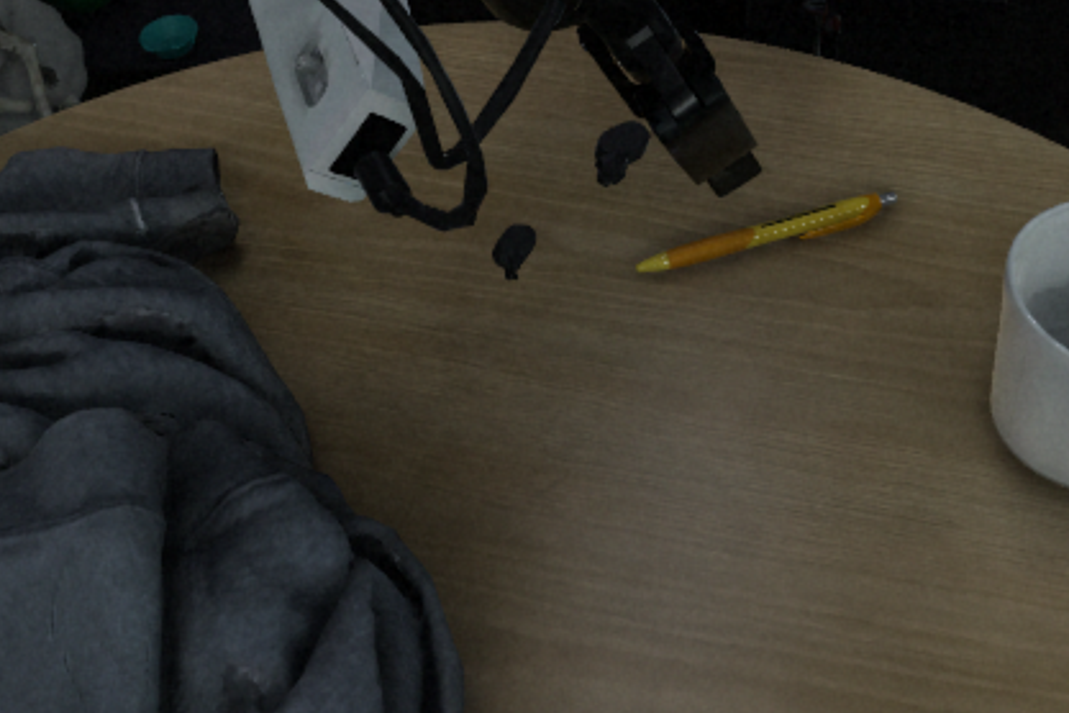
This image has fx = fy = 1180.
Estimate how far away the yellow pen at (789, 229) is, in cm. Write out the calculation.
Physical span ≈ 13.8 cm
Opposite edges: (637, 271), (896, 200)
Apparent span = √((896 - 637)² + (271 - 200)²) = 269 px
Distance = focal length · physical span / apparent span = 1180 · 13.8 / 269 = 60.5 cm
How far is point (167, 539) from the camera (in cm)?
44.1
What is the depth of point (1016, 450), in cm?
48.8
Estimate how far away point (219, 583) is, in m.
0.407
